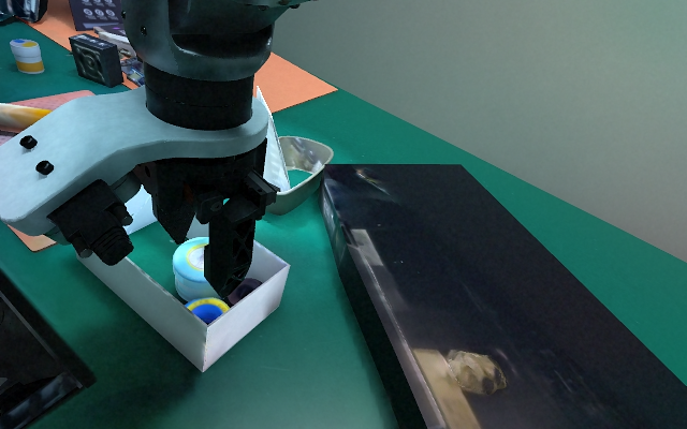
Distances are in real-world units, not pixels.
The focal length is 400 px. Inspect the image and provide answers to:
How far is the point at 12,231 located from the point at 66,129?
10.99 inches

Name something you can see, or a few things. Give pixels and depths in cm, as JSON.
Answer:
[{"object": "white open box", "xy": [170, 311], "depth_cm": 29.4}, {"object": "white jar", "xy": [31, 48], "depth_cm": 56.5}, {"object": "black box", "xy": [105, 62], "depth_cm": 57.4}]

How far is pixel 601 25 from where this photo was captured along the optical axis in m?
1.524

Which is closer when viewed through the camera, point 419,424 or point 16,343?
point 419,424

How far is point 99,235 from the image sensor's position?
145 mm

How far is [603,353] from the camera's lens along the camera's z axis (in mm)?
352

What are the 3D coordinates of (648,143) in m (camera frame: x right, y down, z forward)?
(1.220, -0.285, 1.593)

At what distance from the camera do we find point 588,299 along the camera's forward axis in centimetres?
40.4

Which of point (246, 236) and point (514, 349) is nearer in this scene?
point (246, 236)

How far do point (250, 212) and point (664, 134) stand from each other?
189.6 centimetres

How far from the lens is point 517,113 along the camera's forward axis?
1828 millimetres

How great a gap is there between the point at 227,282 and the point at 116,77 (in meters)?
0.520

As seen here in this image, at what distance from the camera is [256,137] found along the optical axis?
192mm

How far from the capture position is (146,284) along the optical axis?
298 millimetres

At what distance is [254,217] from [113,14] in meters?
0.779

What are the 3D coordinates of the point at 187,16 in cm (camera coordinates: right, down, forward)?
(-5.6, -7.1, 14.2)

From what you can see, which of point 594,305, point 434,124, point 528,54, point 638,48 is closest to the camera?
point 594,305

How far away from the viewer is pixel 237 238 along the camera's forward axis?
0.210 m
